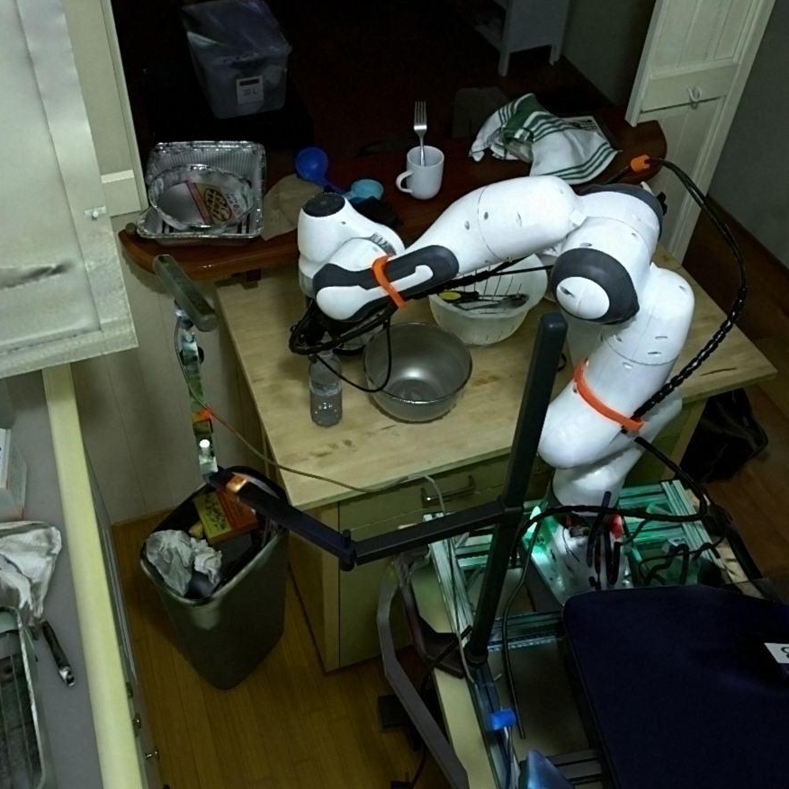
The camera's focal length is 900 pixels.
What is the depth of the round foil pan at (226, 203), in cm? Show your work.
True size ≈ 22.9 cm
Edges: (149, 198), (254, 198)
Size in pixels = 254 - 149 = 105 px
Distance = focal length * true size / size in pixels = 900 * 22.9 / 105 = 196.3 cm
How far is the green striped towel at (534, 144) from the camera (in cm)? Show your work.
True size ≈ 27.2 cm
Edges: (489, 117), (589, 179)
Size in pixels = sqrt((589 - 489)^2 + (179 - 117)^2) = 118 px
Distance = focal length * true size / size in pixels = 900 * 27.2 / 118 = 207.5 cm
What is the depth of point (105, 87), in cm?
175.1
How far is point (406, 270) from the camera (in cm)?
128.4
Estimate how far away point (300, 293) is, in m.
2.071
